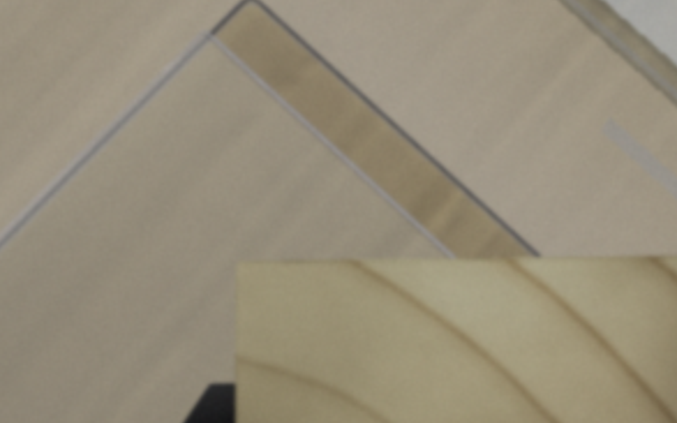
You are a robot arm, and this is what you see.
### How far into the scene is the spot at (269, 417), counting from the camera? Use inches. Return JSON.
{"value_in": 4.3}

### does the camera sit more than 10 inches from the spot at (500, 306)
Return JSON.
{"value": false}

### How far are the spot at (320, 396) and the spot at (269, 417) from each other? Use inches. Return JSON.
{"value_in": 0.2}

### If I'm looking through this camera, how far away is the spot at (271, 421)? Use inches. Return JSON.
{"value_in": 4.3}

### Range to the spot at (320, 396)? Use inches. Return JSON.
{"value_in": 4.3}

